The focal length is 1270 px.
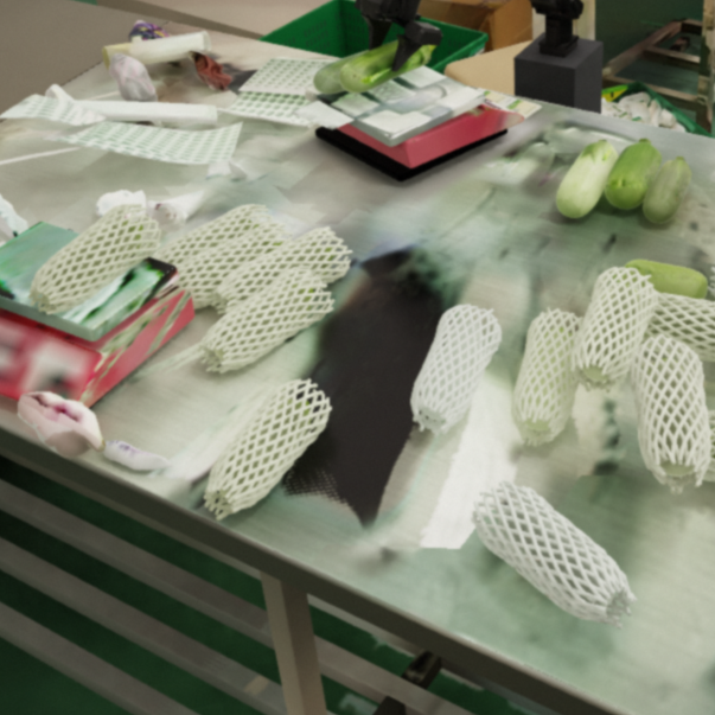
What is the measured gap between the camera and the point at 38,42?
2.959m

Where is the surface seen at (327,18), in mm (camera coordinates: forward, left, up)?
(3765, 88, 1004)

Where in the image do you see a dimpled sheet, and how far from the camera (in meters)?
(192, 149), 2.402 meters

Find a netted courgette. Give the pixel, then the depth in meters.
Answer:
(280, 427), 1.678 meters

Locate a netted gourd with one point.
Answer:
[615, 312]

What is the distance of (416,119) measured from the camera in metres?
2.245

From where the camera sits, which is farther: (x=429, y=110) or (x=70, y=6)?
(x=70, y=6)

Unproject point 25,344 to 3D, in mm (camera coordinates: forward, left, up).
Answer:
(1878, 490, 19)

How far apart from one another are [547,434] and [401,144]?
74.8 centimetres

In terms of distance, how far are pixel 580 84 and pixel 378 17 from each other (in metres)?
0.616

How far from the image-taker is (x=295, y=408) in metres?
1.725

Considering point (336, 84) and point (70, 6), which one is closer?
point (336, 84)

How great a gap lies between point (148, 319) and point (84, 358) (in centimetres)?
12.1

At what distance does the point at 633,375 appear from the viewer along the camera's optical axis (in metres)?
1.572

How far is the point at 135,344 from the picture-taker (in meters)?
1.887

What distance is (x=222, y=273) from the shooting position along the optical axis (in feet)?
6.595

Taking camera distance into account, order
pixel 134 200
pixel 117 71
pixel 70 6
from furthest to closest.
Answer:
pixel 70 6 → pixel 117 71 → pixel 134 200

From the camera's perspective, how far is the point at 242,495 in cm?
161.0

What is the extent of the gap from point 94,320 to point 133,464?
9.24 inches

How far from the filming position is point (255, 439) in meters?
1.652
